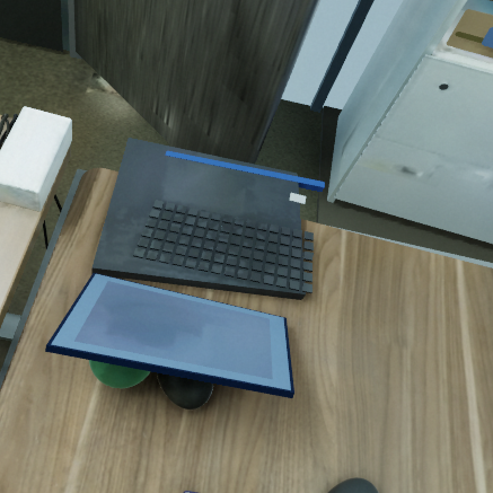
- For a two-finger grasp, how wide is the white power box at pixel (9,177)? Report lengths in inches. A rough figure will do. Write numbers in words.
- Three inches
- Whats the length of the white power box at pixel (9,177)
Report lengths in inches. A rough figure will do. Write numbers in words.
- Six inches
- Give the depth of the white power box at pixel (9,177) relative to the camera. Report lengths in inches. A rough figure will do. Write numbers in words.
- Twenty-nine inches
